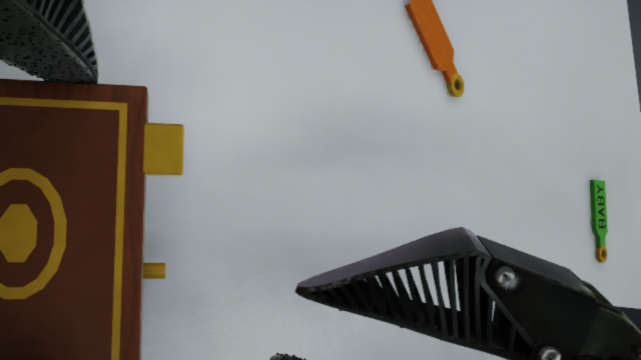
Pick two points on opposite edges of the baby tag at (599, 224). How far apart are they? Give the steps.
Physical span ≈ 6.7 cm
Edges: (597, 180), (601, 262)
Span in pixels = √((601 - 597)² + (262 - 180)²) = 82 px
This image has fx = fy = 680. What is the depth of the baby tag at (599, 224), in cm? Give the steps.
Depth = focal length × physical span / span in pixels = 680 × 6.7 / 82 = 55.6 cm
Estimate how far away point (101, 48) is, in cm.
24.8
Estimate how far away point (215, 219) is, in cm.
27.9
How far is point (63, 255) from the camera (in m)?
0.17
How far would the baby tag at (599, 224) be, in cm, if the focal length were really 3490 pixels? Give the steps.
Depth = focal length × physical span / span in pixels = 3490 × 6.7 / 82 = 285.2 cm
